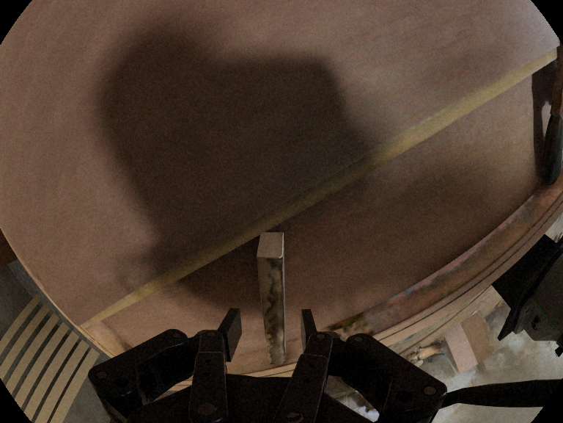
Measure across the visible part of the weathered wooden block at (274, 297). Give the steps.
Actual size ≈ 1.9 cm
Opposite edges: (261, 298), (285, 297)
Size in pixels = sqrt((285 - 261)^2 + (298 - 297)^2) = 24 px
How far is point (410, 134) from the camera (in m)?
0.12
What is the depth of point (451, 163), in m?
0.15
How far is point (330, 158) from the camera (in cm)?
11.9
